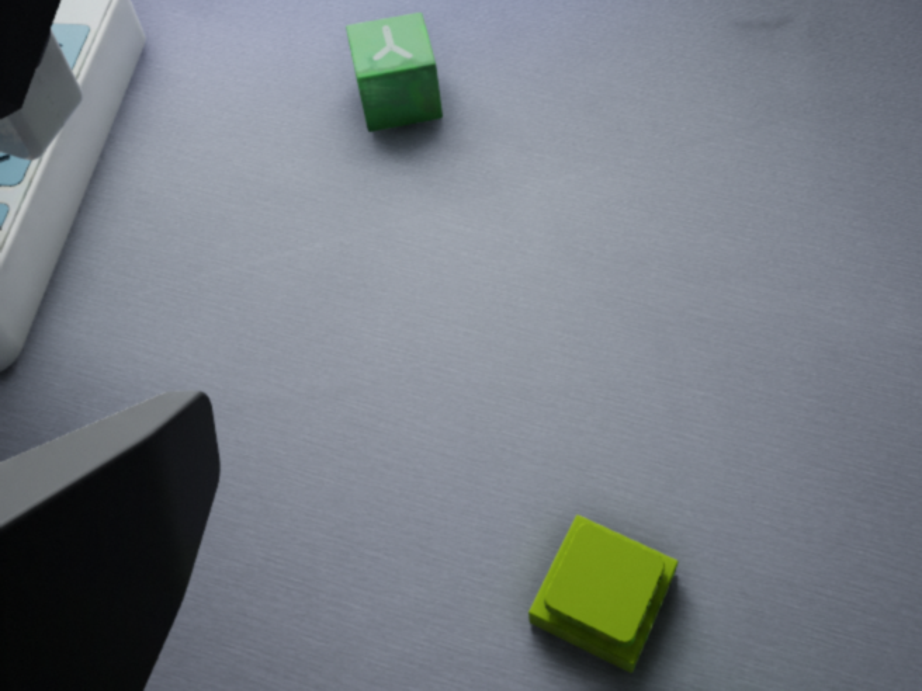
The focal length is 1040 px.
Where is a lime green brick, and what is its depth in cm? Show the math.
Pixel: (609, 620)
Edges: (578, 647), (629, 539)
Size in the image = sqrt((629 - 578)**2 + (647 - 539)**2) = 119 px
True size ~ 3.2 cm
Depth = focal length * true size / size in the image = 1040 * 3.2 / 119 = 28.0 cm
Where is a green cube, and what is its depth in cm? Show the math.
Pixel: (395, 44)
Edges: (385, 18), (406, 124)
Size in the image = sqrt((406 - 385)**2 + (124 - 18)**2) = 108 px
True size ~ 4.0 cm
Depth = focal length * true size / size in the image = 1040 * 4.0 / 108 = 38.5 cm
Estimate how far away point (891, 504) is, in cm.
30.9
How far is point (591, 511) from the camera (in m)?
0.309
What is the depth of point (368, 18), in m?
0.430
